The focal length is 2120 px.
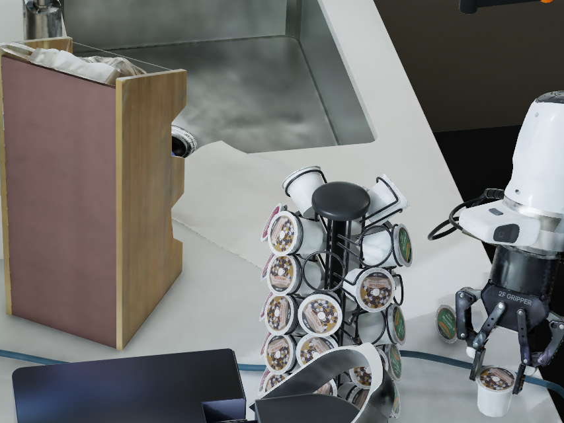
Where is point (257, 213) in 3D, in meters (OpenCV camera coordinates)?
(-0.034, 0.003, 2.908)

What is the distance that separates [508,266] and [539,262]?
36mm

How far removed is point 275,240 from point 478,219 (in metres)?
0.23

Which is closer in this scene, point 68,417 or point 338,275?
point 68,417

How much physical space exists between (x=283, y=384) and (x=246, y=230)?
779 millimetres

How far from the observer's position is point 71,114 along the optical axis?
2483 millimetres

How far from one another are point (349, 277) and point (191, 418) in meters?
0.36

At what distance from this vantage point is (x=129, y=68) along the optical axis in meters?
2.50

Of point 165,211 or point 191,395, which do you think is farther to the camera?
point 165,211

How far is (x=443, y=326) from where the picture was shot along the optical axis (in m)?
2.70

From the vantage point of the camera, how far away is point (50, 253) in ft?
8.61

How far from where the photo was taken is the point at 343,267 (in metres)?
2.35

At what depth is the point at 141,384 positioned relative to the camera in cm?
213.4

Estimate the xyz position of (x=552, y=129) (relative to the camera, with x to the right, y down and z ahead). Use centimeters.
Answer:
(30.4, -9.2, 237.6)

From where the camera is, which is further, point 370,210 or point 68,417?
point 370,210

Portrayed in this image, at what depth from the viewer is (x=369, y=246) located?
2389mm

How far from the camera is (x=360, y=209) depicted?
2.36 metres
